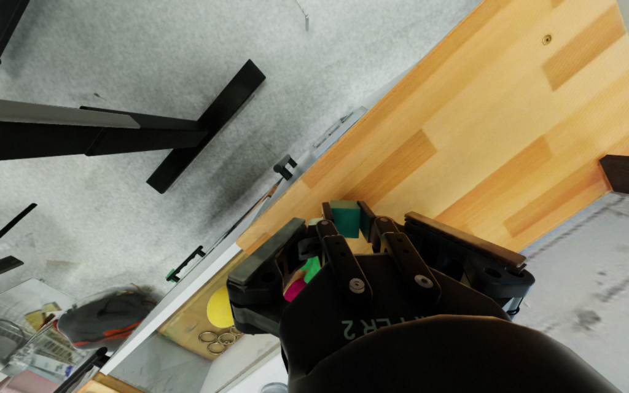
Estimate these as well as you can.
Query: Find the gripper displacement, left-right and up-down in the camera view, that aligns it with the metal rings.
Result: 24.0 cm left; 35.8 cm down.
